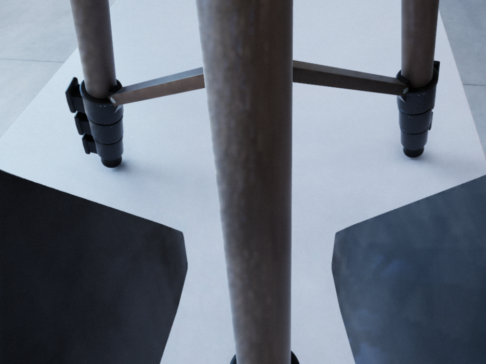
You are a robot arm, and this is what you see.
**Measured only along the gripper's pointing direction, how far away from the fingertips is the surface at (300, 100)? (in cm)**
Roughly 28.6 centimeters

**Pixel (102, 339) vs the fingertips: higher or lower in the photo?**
Lower

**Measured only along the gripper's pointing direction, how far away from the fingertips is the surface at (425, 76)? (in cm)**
Roughly 16.6 centimeters

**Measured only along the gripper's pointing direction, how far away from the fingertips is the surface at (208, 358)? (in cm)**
Roughly 6.2 centimeters

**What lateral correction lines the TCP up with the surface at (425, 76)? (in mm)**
Right 100 millimeters

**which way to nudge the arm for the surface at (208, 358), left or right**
Left

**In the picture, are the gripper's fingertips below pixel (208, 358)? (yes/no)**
No

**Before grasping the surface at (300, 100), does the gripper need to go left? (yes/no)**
No

